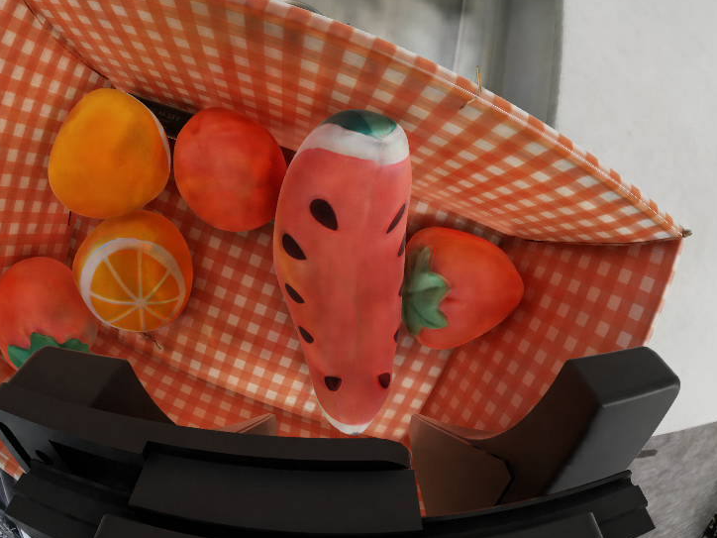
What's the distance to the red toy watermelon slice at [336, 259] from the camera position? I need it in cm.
12.0 cm
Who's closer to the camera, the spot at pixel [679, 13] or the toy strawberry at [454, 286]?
the toy strawberry at [454, 286]
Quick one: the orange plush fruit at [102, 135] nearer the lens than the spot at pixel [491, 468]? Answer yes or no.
no
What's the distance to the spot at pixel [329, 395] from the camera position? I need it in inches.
6.1 in
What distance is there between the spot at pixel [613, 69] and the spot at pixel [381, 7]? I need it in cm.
21.9 cm
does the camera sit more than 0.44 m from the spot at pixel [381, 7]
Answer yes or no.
no
